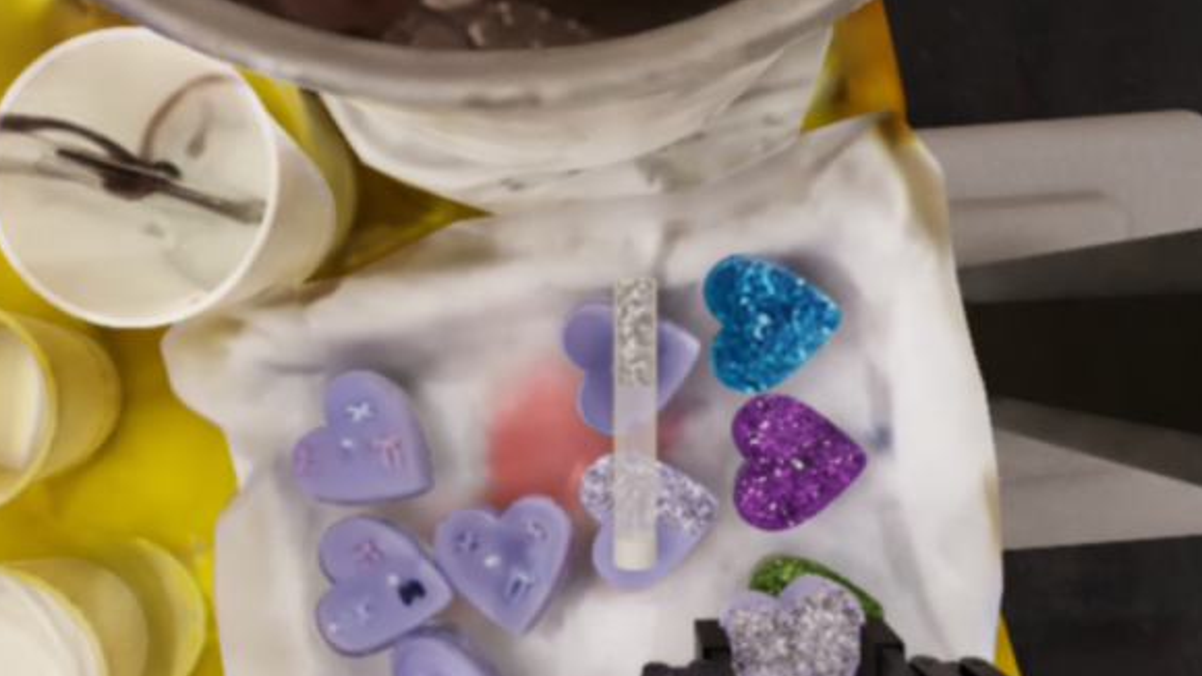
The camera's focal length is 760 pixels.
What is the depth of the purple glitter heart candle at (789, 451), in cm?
20.9
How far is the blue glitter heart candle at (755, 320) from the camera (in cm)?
20.7
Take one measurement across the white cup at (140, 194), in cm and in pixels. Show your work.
Physical size ~ 6.5 cm
Opposite edges: (30, 286), (257, 97)
Apparent size = sqrt((257 - 30)**2 + (286 - 97)**2) = 295 px
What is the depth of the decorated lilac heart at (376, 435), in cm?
20.4
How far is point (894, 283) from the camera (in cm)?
21.0
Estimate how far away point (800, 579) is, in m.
0.20
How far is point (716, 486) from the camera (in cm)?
22.3
